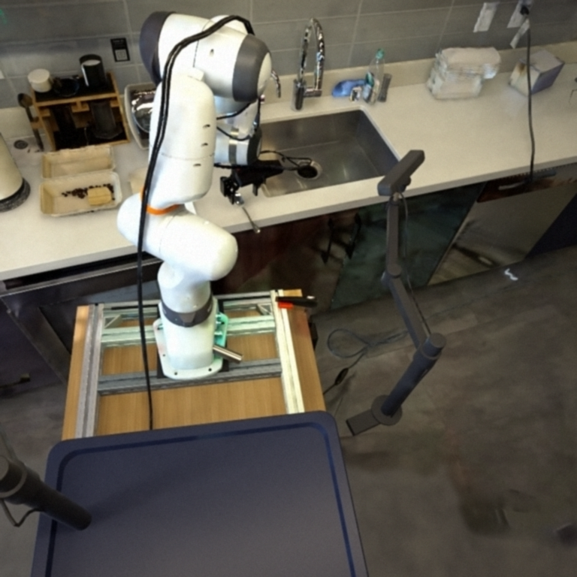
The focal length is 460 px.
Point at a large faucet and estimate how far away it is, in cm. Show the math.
Position in the image: (297, 97)
Edge pixels: (291, 94), (316, 97)
Apparent size = √((316 - 291)² + (97 - 94)²) = 25 px
Real size ≈ 10.1 cm
Depth = focal length × real size / apparent size = 460 × 10.1 / 25 = 185.8 cm
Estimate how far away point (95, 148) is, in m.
1.56
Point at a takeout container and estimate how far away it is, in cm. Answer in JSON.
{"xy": [101, 164], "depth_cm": 155.7}
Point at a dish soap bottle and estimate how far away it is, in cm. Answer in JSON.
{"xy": [374, 85], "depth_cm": 182.5}
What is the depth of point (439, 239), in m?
2.03
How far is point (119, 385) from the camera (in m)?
1.08
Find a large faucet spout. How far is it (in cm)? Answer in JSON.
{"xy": [319, 77], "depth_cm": 151.5}
